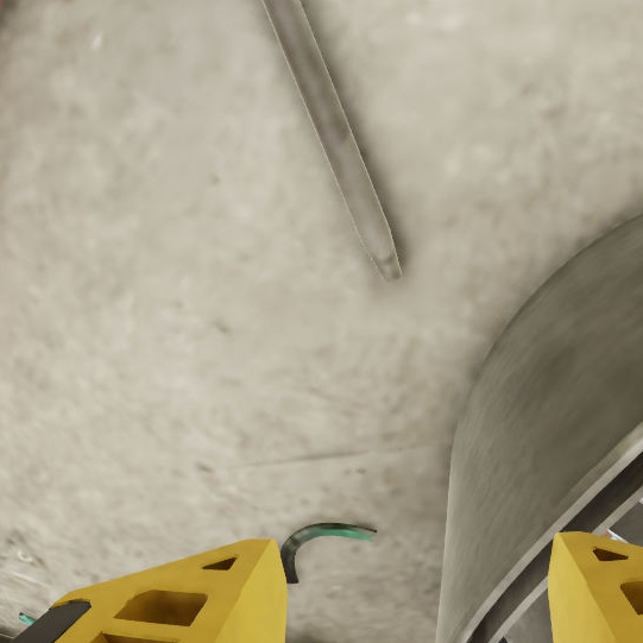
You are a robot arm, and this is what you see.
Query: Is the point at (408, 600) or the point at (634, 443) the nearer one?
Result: point at (634, 443)
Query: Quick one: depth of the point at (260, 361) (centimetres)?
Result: 27.5
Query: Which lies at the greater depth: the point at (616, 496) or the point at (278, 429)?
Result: point at (278, 429)
